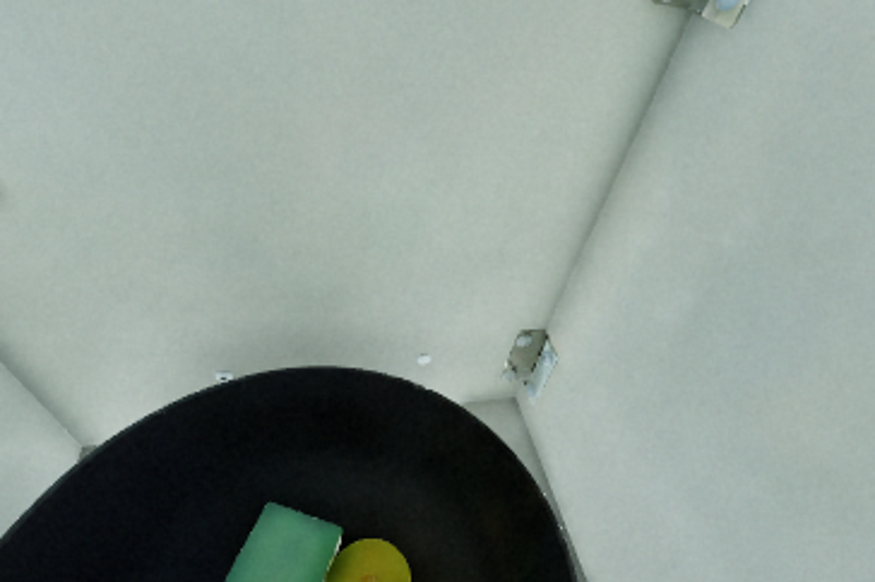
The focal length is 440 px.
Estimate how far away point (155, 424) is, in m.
0.16
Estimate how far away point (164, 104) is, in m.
0.12
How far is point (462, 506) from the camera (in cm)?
20.0
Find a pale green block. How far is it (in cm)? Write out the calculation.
Location: (275, 566)
Opposite edges: (245, 543), (326, 575)
Span in the image = sqrt((326 - 245)^2 + (575 - 543)^2) = 87 px
Real span: about 3.4 cm
Depth = focal length * real span / span in the image = 440 * 3.4 / 87 = 17.2 cm
